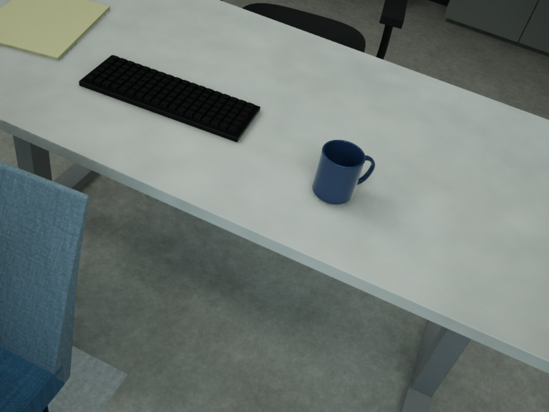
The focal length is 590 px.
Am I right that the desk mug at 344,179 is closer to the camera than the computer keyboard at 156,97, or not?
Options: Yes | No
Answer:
Yes
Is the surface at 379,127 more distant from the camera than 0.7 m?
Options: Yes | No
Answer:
Yes
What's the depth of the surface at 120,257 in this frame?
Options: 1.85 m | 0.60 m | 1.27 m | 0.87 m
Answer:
1.85 m
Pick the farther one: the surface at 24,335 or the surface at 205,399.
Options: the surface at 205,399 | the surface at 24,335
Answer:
the surface at 205,399
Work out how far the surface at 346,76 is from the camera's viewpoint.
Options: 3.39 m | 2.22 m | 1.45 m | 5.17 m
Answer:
1.45 m
